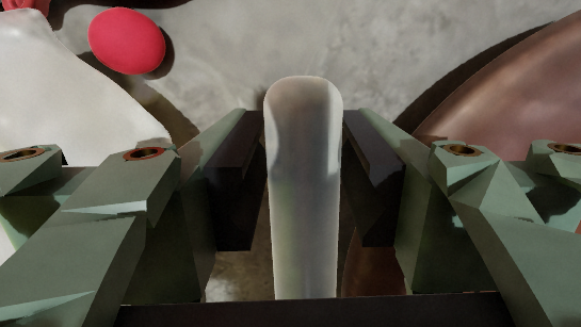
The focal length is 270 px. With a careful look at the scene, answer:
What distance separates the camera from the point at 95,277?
2.3 cm

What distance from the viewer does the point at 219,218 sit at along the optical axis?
6.1cm

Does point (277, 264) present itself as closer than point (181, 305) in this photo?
No

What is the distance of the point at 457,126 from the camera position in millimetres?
89

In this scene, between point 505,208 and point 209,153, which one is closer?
point 505,208

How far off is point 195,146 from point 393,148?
46 millimetres

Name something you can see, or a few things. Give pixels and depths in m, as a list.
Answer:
- white rolling pin (295, 174): 0.087 m

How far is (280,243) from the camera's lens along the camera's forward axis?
10.0cm

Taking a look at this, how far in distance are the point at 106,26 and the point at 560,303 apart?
13.5cm

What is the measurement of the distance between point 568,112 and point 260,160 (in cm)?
10.7

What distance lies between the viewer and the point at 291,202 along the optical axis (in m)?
0.091

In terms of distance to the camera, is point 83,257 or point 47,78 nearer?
point 83,257

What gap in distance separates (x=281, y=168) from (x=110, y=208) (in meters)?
0.058

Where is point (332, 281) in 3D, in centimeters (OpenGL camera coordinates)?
(1.7, -4.7, -10.8)

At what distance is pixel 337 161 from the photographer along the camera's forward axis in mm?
91

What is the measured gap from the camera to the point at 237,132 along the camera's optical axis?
0.250ft

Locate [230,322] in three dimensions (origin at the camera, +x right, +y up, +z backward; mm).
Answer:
(-5, -13, -24)

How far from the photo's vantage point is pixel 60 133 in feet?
0.285
